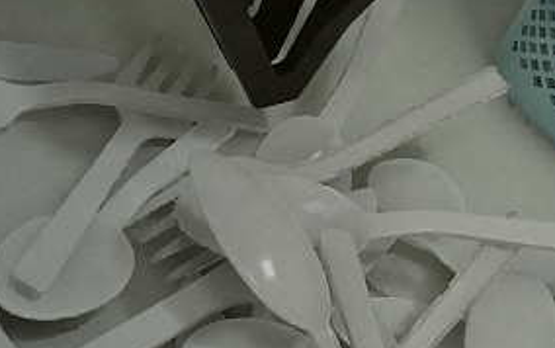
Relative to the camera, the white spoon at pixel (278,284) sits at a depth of seventeen inches.
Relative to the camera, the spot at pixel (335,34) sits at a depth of twenty-one inches.
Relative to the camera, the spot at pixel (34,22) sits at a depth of twenty-two inches.
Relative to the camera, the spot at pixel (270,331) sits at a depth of nineteen inches.
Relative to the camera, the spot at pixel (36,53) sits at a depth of twenty-one inches.
